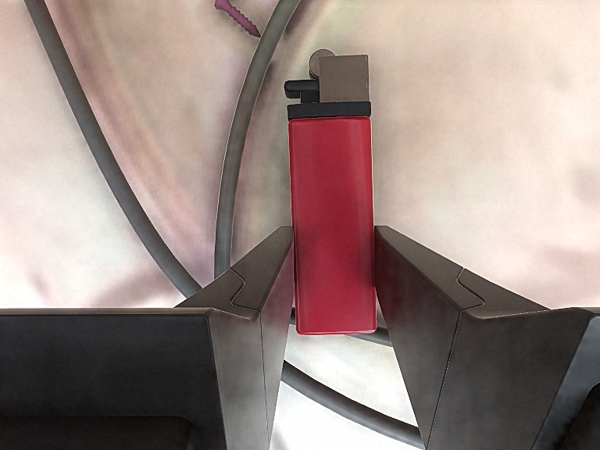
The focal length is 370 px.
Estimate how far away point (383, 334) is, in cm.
11.6
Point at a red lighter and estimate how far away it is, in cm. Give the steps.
Pixel: (322, 208)
Edges: (325, 49), (339, 334)
Span in the image = √((339 − 325)² + (334 − 49)²) = 285 px
Real span ≈ 8.0 cm
Distance from the camera = focal length × real span ÷ span in the image = 370 × 8.0 ÷ 285 = 10.4 cm
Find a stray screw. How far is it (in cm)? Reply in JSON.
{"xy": [248, 25], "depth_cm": 12.3}
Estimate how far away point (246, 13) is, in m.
0.127
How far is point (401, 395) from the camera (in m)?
0.133
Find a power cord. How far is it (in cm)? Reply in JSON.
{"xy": [102, 155], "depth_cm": 11.3}
